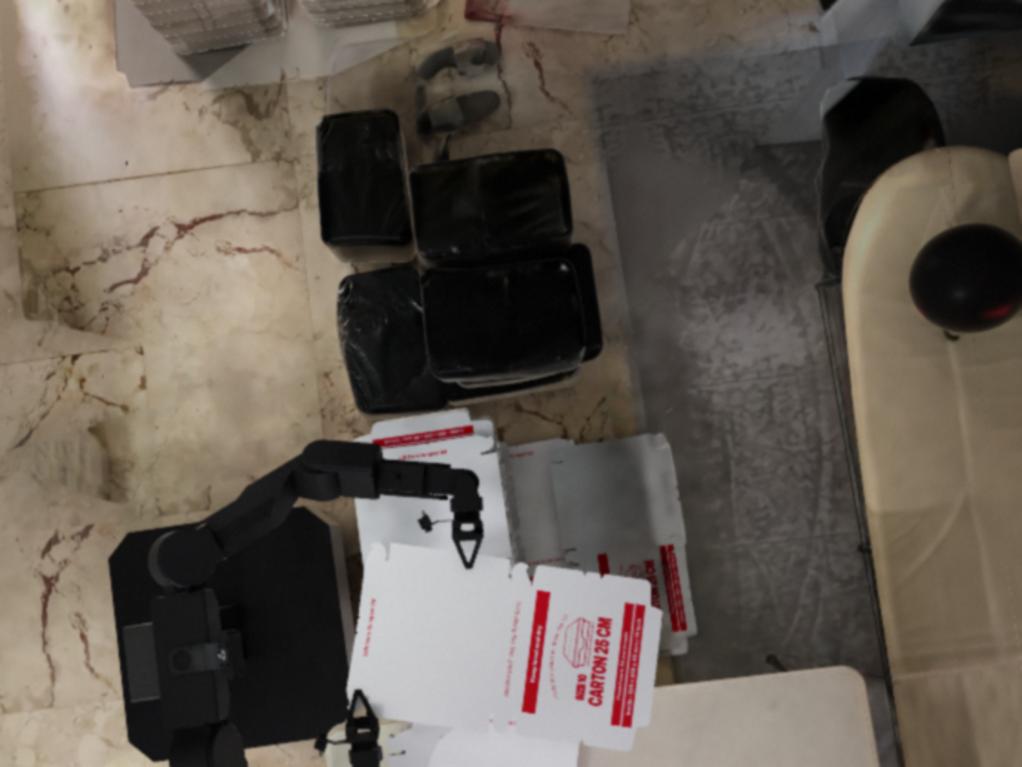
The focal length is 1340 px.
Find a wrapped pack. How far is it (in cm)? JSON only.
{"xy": [505, 195], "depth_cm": 327.1}
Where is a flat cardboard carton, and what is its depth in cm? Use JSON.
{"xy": [462, 628], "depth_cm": 286.3}
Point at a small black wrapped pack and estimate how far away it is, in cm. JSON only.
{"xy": [365, 155], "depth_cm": 375.6}
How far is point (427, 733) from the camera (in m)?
2.931
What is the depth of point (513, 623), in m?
2.865
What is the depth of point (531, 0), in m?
4.012
